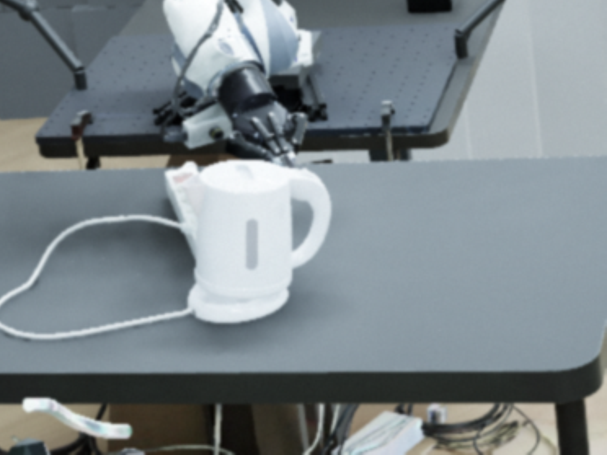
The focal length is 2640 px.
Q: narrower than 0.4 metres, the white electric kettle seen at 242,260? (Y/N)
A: Y
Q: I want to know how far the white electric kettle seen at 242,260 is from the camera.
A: around 3.5 metres
